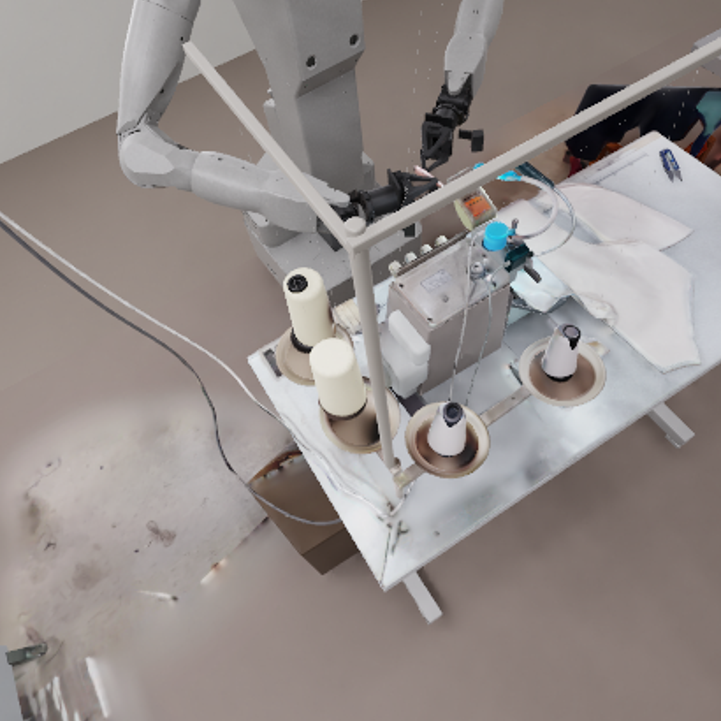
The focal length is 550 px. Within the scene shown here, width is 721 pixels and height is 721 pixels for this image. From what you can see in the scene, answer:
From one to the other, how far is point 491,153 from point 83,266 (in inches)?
71.84

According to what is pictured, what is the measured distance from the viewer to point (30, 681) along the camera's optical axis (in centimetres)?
158.3

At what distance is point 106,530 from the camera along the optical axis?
1779 mm

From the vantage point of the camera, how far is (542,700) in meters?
1.450

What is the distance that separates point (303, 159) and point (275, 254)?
1.468 feet

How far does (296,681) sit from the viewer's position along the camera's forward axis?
152.3cm

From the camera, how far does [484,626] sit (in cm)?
154.6

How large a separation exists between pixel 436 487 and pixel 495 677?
83.2 centimetres

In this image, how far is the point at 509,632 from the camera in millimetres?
1534

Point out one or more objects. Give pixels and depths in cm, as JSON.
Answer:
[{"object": "cream thread cone", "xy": [343, 387], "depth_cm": 74.7}, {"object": "large fabric panel", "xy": [651, 313], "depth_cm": 110.1}, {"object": "white thread cone", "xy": [560, 368], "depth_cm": 85.5}]

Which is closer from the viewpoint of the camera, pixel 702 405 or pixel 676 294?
pixel 676 294

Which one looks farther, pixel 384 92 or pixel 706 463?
pixel 384 92

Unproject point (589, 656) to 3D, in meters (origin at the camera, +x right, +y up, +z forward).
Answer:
(0.614, -0.795, 1.489)

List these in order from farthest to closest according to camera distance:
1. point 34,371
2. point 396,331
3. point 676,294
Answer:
point 34,371, point 676,294, point 396,331

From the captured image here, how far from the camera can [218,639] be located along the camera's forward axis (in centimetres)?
159.2

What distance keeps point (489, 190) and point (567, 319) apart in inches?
53.99

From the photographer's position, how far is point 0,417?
202.0cm

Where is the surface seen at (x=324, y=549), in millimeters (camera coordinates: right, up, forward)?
(-95, -493, 1440)
